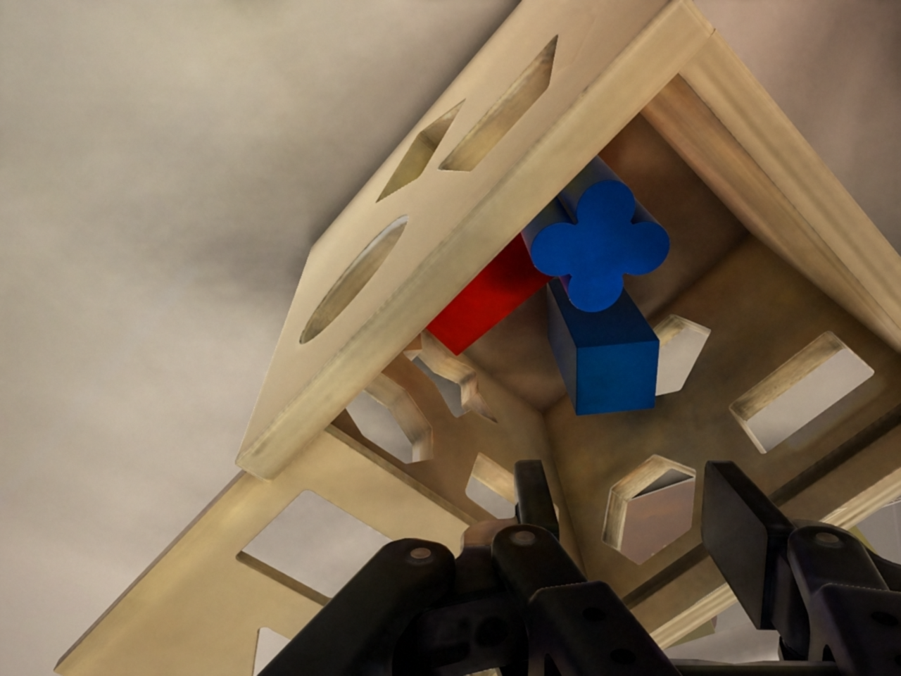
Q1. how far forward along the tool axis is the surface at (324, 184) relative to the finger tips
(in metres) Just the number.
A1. 0.122

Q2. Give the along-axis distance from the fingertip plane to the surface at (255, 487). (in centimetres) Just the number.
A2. 1.0

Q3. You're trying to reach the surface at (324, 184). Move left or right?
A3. left

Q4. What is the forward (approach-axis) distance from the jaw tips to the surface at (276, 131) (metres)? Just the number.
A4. 0.114

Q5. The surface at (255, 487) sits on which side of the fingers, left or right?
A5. left

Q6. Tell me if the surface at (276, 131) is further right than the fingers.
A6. no

